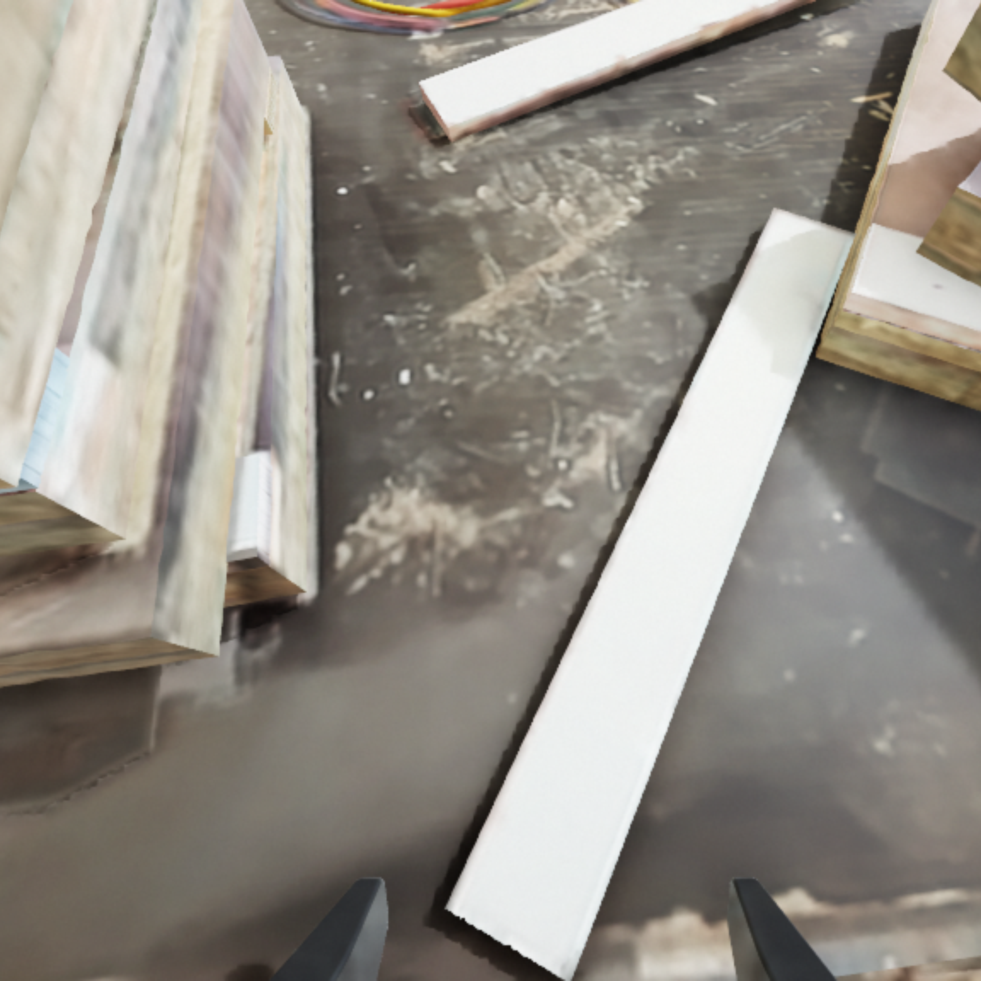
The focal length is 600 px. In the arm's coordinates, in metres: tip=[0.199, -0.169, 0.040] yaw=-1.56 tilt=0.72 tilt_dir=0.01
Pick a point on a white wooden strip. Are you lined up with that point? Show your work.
White wooden strip: at (515, 884)
Spot straight below the gripper: (560, 876)
Offset right in the picture ~ -0.009 m
Offset up in the picture ~ -0.002 m
Picture right, in the arm's axes = (cos(yaw), sin(yaw)) = (cos(-1.56), sin(-1.56)) = (0.011, -1.000)
Picture up, in the arm's axes = (-sin(yaw), cos(yaw)) = (1.000, 0.011)
Move = offset right * picture right + offset up * picture up = -0.009 * (0.011, -1.000) + (-0.002) * (1.000, 0.011) = (-0.002, 0.009) m
Goal = tip + move = (0.199, -0.169) + (-0.002, 0.009) = (0.197, -0.160) m
Length of the move = sqrt((-0.002)**2 + 0.009**2) = 0.009 m
Lined up (within 0.02 m)? 0.009 < 0.02, so yes
